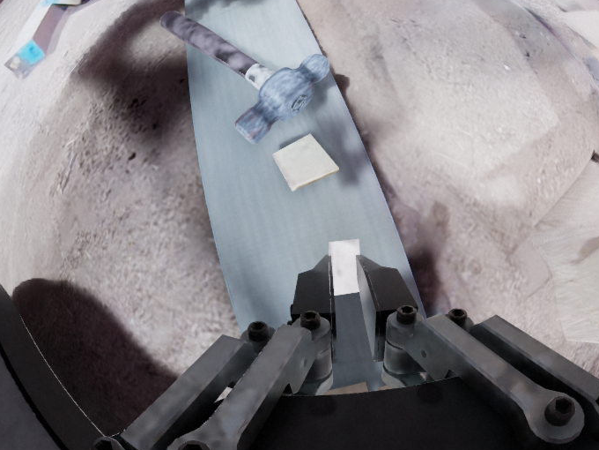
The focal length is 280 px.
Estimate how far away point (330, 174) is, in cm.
21.2
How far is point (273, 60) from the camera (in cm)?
24.1
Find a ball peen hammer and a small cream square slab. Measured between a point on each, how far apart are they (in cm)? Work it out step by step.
Ball peen hammer: at (281, 101), depth ≈ 19.9 cm
Small cream square slab: at (297, 163), depth ≈ 20.3 cm
Offset in the image plane ≈ 4.9 cm
Depth offset = 20.3 - 19.9 = 0.4 cm
Total distance = √(offset in the image plane² + depth offset²) = √(4.9² + 0.4²) = 4.9 cm
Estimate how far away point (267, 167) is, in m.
0.217
